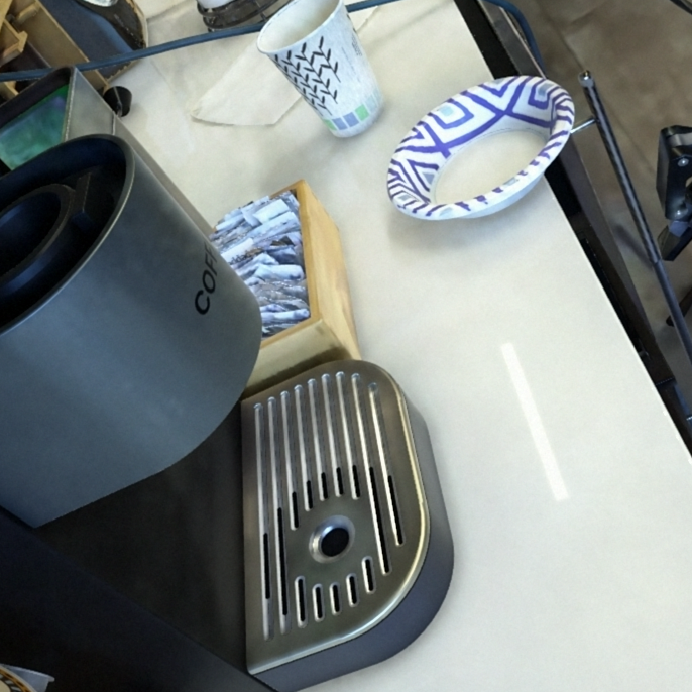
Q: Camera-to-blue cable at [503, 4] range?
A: around 0.925 m
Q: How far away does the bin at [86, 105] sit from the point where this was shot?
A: around 0.677 m
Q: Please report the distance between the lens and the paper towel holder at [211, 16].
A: around 1.133 m
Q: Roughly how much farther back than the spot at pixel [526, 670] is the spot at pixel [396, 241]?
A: around 0.267 m
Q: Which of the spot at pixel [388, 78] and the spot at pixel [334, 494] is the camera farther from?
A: the spot at pixel [388, 78]
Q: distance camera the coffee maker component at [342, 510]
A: around 0.508 m
